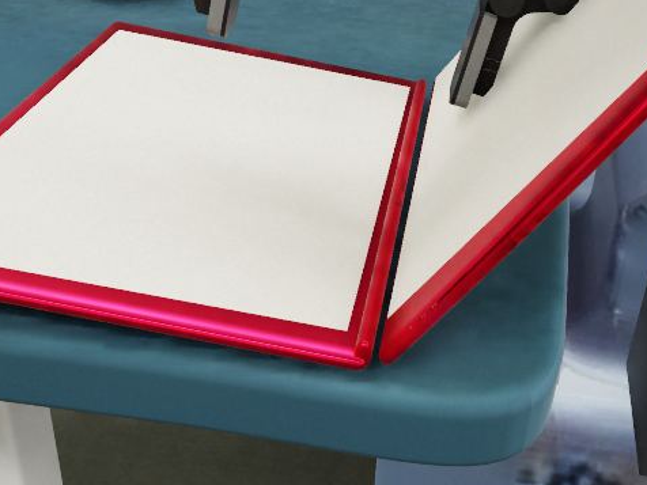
The estimated depth of the red certificate folder located at column 216, row 144 from the camera is 38.6 centimetres.
Looking through the camera, point column 155, row 175 is about 35.9 centimetres away.
Between point column 204, row 410 and the red certificate folder located at column 216, row 144, the distance is 12.6 centimetres.
Straight-line distance, point column 23, row 94 to point column 487, row 171: 24.4 centimetres.
Between point column 487, row 171 and point column 108, row 23, the one closer to the camera is point column 487, row 171.
Comparing how far point column 23, row 94 and point column 49, row 356 are from the camera, the nearer is point column 49, row 356.
